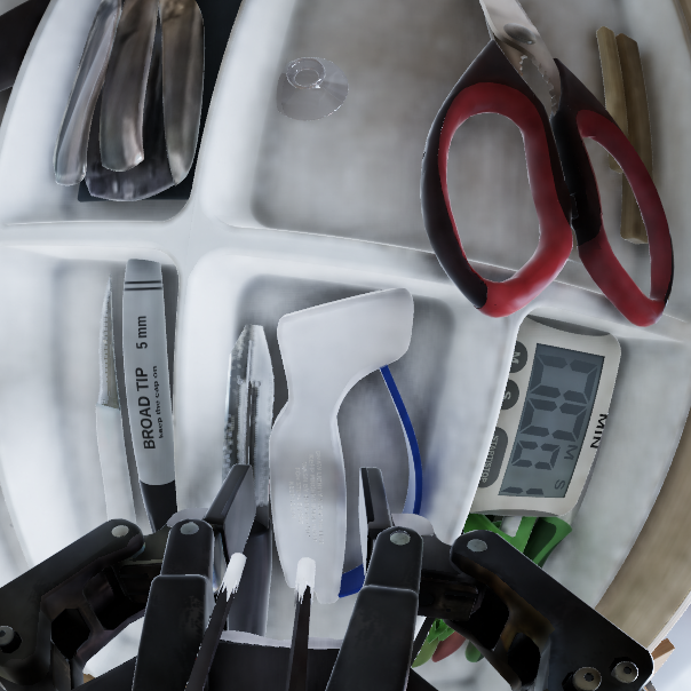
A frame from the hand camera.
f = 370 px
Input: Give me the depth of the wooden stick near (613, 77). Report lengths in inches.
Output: 4.3 in or so.
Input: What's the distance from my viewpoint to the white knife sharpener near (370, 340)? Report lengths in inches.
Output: Approximately 4.7 in.
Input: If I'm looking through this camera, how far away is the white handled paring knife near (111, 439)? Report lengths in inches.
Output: Looks like 5.5 in.
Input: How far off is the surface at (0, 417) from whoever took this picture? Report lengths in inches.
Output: I'd say 4.0 in.
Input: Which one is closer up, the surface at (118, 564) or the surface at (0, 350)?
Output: The surface at (118, 564) is closer.
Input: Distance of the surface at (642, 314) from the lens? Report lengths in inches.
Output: It's 3.3 in away.
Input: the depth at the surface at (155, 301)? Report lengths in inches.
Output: Maybe 4.8 in.
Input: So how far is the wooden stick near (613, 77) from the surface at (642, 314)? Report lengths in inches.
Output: Around 5.0 in, point to point.
